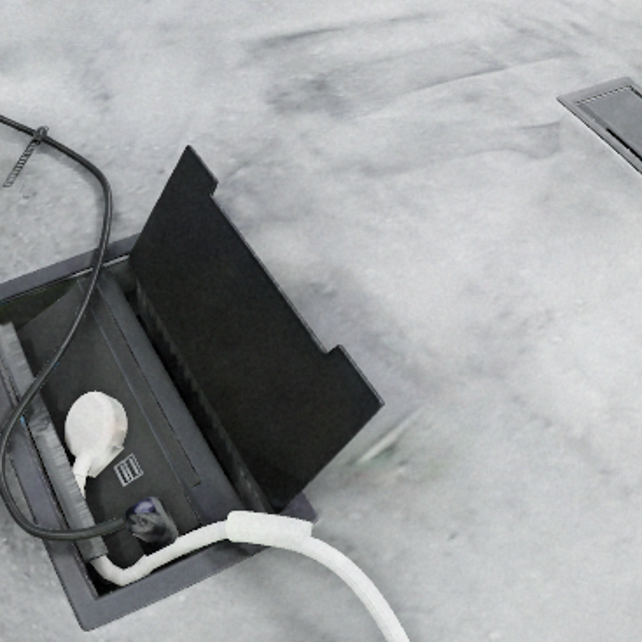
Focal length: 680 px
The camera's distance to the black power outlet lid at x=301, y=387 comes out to 34 centimetres.
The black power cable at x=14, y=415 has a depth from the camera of 35 centimetres.
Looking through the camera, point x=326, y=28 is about 64 centimetres away.
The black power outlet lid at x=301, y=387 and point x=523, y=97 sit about 43 centimetres from each other.
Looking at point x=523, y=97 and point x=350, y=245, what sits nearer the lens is point x=350, y=245.
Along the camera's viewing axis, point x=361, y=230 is 48 centimetres out.
